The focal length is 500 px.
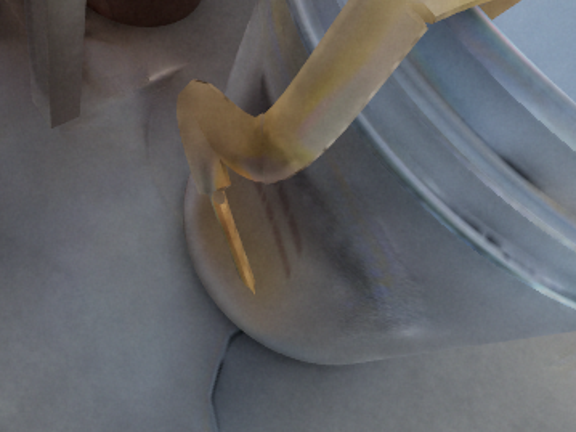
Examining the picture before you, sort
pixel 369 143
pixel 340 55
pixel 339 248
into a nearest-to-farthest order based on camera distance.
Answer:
pixel 340 55, pixel 369 143, pixel 339 248

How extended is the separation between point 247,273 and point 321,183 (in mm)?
58

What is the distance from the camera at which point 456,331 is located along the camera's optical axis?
0.924 ft

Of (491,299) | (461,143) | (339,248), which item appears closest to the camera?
(461,143)

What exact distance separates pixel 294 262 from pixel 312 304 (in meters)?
0.038

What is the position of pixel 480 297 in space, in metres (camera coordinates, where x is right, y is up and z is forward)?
(0.077, -0.033, 0.233)

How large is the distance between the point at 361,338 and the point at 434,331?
0.059 meters

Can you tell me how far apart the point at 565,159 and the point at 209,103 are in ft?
0.345

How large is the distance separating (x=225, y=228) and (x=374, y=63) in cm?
8.8

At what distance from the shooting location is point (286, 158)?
0.501ft

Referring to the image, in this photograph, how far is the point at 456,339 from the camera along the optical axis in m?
0.299

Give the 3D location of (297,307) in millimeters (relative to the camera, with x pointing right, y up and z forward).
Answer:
(3, -59, 339)

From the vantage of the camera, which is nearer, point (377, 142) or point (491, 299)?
point (377, 142)

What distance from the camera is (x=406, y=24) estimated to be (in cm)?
12.5

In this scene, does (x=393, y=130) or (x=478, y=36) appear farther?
(x=393, y=130)

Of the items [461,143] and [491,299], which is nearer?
[461,143]

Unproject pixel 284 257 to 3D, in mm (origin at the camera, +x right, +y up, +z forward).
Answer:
(-5, -24, 303)

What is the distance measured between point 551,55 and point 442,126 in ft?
1.043

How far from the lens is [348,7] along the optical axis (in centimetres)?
13.5

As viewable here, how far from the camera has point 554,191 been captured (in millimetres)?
166

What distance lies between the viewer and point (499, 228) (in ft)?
0.621

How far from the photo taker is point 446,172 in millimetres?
184

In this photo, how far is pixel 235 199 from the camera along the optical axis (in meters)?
0.324
